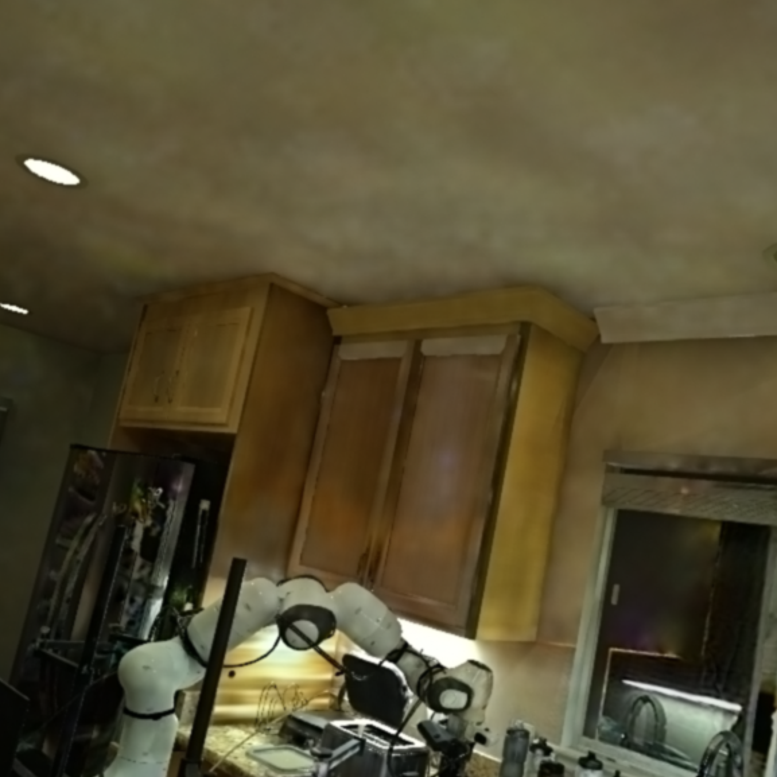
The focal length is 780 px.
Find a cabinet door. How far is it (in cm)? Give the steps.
Location: (446, 370)
Edge pixels: (416, 615), (466, 336)
Size in pixels = √((466 - 416)² + (615 - 336)²) = 283 px
Real size ≈ 86.0 cm
Distance from the camera = focal length × real size / size in pixels = 780 × 86.0 / 283 = 237.0 cm
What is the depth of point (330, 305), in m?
2.86
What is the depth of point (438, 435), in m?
2.41
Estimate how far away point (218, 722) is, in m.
2.55
